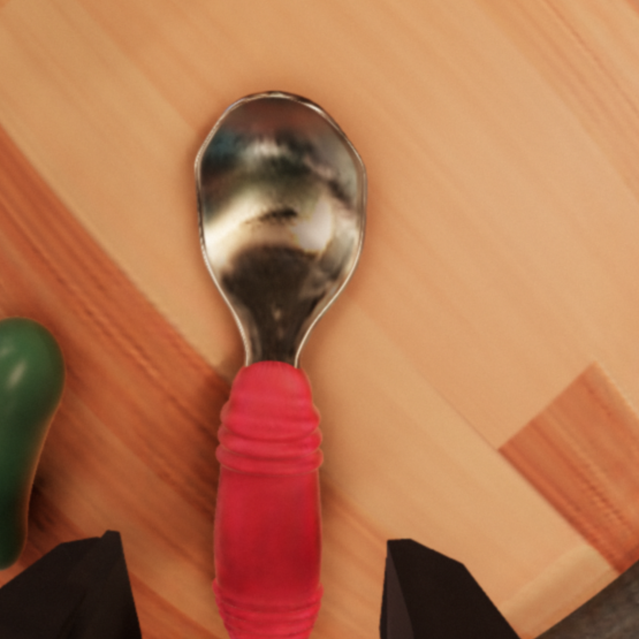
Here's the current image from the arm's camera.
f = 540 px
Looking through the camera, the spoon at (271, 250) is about 10.1 centimetres away.
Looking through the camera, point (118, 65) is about 9.4 centimetres away.
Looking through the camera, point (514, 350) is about 10.9 centimetres away.
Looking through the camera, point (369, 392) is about 11.1 centimetres away.
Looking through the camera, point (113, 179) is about 10.0 centimetres away.
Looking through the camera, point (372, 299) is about 10.6 centimetres away.
